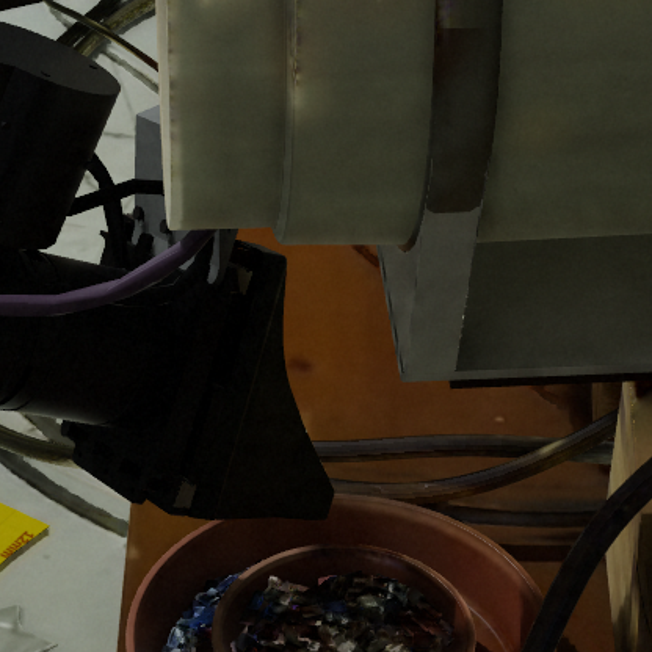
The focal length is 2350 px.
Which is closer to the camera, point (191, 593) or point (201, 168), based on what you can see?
point (201, 168)

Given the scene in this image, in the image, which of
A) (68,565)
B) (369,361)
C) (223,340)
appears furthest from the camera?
(369,361)

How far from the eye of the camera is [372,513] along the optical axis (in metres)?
0.971

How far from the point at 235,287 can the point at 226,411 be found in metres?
0.047

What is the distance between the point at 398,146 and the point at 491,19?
1.83 inches

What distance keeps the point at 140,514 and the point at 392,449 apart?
112 mm

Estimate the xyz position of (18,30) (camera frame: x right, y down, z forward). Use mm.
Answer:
(-104, -100, 793)

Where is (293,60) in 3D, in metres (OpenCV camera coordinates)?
(-0.008, -0.070, 0.621)

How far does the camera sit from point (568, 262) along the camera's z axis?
778mm

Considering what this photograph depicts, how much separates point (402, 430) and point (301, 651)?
0.181 m

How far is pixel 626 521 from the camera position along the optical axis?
702 mm

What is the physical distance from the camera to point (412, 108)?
24.86 inches

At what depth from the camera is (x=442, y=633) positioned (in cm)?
91.3

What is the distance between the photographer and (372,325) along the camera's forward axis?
44.18 inches

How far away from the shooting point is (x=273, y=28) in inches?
24.44

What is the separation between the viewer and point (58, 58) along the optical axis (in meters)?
0.782

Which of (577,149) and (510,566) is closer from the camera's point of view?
(577,149)

